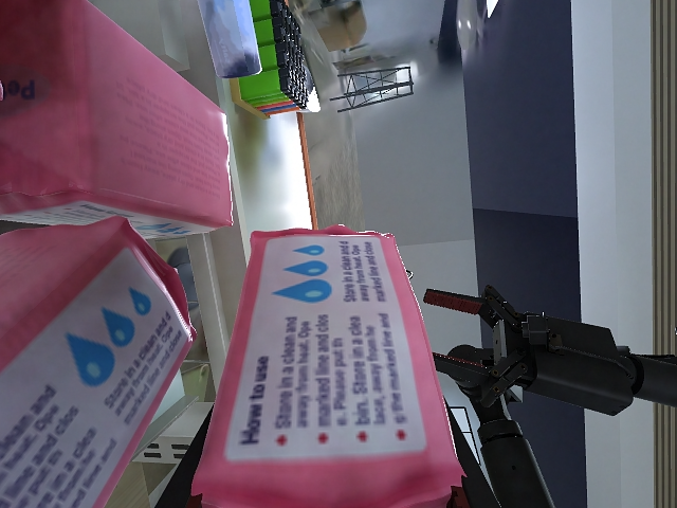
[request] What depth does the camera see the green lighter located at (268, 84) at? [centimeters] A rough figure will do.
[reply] about 34 centimetres
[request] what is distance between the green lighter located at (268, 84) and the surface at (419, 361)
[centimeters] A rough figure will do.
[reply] about 31 centimetres
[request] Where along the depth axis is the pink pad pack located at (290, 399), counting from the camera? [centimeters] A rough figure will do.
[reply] about 11 centimetres
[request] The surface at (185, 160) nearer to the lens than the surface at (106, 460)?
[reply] no
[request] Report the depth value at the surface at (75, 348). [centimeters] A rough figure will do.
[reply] about 12 centimetres
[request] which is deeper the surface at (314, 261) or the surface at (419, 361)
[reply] the surface at (314, 261)
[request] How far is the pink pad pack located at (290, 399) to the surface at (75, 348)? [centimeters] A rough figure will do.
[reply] about 8 centimetres
